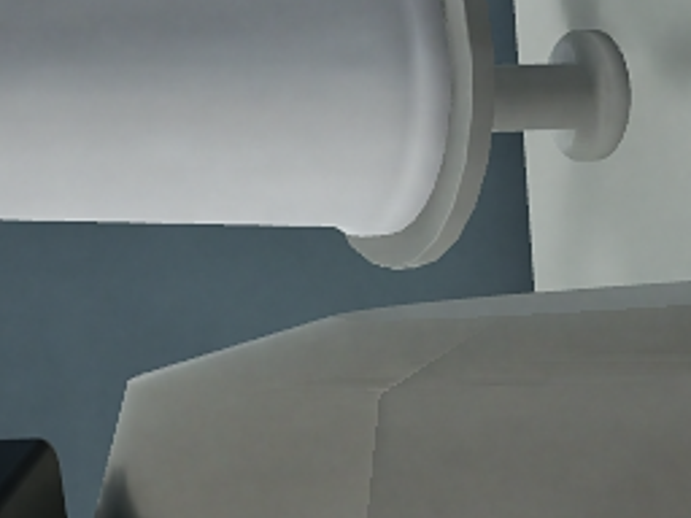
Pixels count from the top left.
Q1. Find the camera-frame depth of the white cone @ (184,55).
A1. 32.8 cm.

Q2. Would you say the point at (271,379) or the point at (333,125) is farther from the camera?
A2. The point at (333,125).

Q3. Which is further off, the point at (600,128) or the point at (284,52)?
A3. The point at (600,128).

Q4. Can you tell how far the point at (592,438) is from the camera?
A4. 8.5 cm.

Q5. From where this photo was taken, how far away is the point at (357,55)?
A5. 33.9 cm.

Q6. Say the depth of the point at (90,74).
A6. 32.2 cm.

